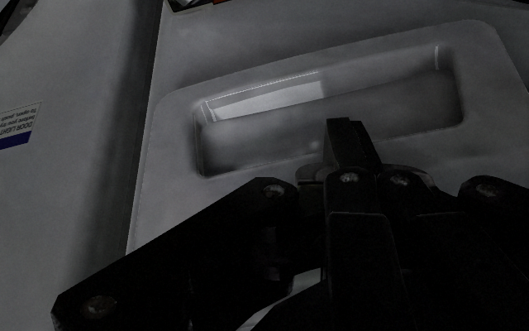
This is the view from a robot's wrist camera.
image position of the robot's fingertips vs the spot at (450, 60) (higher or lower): lower
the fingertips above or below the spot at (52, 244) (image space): above
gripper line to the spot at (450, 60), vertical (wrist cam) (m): up 0.016
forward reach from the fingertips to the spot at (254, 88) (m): 0.052
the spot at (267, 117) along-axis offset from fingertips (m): 0.047
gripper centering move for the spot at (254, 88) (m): left 0.026 and up 0.002
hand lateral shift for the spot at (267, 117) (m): left 0.021
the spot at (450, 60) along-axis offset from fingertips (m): 0.041
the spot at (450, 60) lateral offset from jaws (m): right 0.047
